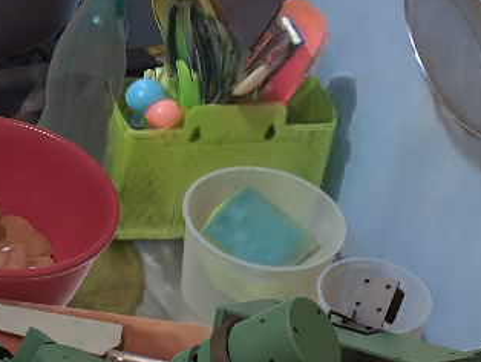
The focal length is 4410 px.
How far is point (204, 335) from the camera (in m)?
3.443
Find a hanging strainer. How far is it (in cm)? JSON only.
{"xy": [458, 23], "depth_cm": 340.6}
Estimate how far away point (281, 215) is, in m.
3.527
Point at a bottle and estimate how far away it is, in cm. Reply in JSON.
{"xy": [86, 118], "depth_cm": 353.2}
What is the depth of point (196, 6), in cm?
354.7
